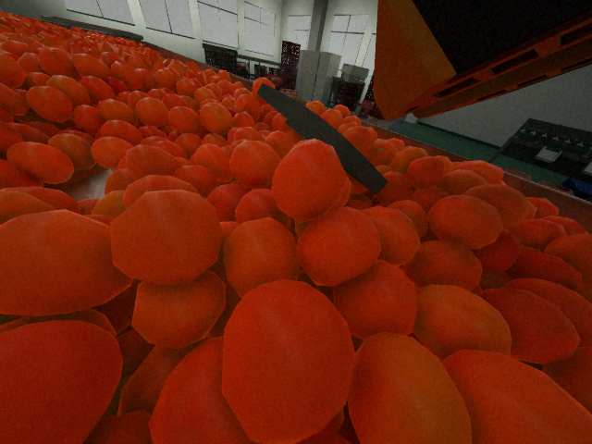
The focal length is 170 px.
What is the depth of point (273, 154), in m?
0.098
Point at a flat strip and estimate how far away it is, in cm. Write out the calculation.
Position in the image: (298, 118)
Edge pixels: (260, 86), (385, 185)
Size in the image = sqrt((385 - 260)**2 + (185 - 86)**2) = 159 px
Real size ~ 11.8 cm
Distance from the camera = focal length * real size / size in the image = 170 * 11.8 / 159 = 12.6 cm
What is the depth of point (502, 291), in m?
0.074
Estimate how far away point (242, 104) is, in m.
0.194
